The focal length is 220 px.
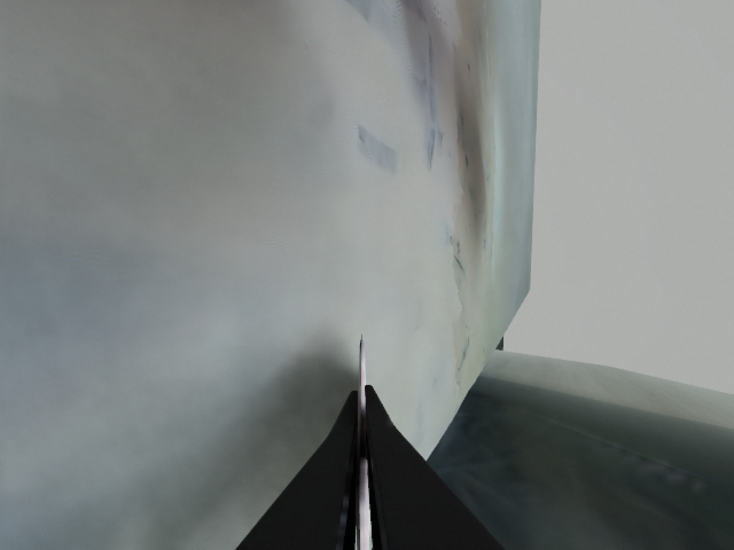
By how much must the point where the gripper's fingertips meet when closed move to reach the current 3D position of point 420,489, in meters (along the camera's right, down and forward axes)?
(0.013, -0.015, -0.057)

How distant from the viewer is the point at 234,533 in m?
0.10

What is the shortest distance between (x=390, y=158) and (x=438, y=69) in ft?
0.52

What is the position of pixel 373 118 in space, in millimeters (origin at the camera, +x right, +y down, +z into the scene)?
(5, -112, 158)

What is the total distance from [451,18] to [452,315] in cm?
36.3

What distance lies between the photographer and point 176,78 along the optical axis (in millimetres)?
76

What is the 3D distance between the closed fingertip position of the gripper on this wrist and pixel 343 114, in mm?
160

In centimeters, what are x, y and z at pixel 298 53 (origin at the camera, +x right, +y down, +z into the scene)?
(-3.4, -11.2, 11.1)

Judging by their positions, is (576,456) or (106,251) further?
(576,456)

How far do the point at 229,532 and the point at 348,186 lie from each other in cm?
18.1

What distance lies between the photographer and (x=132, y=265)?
69 mm

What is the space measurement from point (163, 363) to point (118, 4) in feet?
0.37

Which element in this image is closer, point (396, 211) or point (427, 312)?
point (396, 211)

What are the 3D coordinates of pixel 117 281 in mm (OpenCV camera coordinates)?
(-76, 2, 67)

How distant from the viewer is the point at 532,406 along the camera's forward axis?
0.44m

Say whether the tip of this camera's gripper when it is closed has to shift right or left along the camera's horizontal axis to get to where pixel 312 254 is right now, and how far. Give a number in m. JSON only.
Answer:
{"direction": "left", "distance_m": 0.028}

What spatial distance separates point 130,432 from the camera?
70 millimetres

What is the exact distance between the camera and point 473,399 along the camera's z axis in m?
0.48

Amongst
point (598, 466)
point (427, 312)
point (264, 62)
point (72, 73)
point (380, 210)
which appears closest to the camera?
point (72, 73)

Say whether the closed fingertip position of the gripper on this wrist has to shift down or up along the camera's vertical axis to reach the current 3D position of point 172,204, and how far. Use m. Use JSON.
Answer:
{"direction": "up", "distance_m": 0.081}

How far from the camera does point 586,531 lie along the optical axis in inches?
9.79

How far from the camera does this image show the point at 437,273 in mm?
257

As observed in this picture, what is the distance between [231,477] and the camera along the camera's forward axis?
0.310 feet

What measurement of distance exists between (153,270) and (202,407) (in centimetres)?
5.4

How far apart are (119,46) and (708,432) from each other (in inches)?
29.61

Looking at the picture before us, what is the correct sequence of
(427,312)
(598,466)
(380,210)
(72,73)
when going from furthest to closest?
1. (598,466)
2. (427,312)
3. (380,210)
4. (72,73)

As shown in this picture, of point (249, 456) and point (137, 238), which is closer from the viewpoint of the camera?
point (137, 238)
